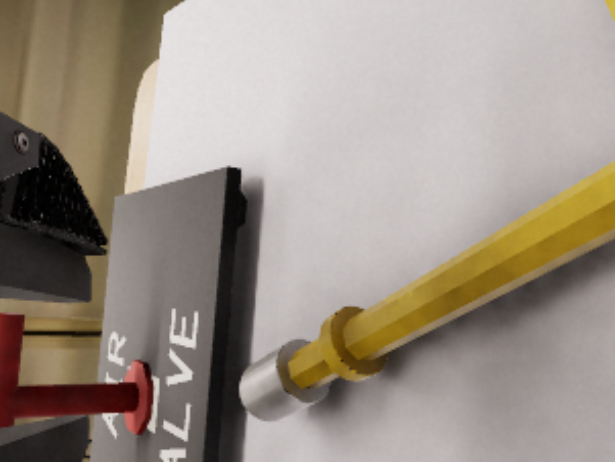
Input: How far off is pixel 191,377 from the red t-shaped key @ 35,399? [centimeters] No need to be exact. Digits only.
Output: 6
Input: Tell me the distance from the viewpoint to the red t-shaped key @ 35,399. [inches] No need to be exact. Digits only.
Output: 10
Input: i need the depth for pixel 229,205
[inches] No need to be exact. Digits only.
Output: 9
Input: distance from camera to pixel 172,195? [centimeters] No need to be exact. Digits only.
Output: 27
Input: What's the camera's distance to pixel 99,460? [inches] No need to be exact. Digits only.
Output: 12
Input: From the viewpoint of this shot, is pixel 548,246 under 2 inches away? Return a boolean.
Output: False
